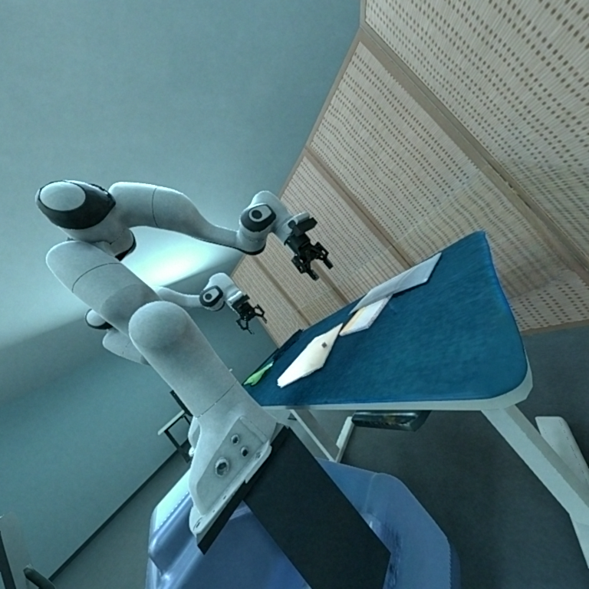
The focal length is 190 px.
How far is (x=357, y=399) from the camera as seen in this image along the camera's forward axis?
33.9 cm

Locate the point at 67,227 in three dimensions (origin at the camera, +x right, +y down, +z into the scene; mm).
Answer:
(-470, -139, 390)

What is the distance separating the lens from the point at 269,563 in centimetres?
45.4

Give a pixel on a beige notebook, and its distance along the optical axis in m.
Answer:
(305, 363), 0.700 m

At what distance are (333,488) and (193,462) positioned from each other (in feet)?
0.99

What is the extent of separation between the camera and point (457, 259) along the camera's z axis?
548 mm

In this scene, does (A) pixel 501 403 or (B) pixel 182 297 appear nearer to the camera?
(A) pixel 501 403

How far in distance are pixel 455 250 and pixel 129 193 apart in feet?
3.15

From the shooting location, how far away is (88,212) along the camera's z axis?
15.35 inches

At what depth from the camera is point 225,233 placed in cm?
64.0

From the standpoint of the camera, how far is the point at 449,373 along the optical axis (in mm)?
252

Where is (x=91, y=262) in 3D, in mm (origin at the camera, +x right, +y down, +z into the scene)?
(-435, -68, 403)

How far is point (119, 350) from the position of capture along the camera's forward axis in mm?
768

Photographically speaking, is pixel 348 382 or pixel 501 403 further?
pixel 348 382

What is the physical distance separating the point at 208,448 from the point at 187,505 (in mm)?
233

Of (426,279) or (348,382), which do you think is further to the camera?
(426,279)

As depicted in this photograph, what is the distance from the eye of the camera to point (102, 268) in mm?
408

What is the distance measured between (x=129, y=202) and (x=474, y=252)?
2.956 ft

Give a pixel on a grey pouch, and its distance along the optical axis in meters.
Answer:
[410,281], 0.630 meters
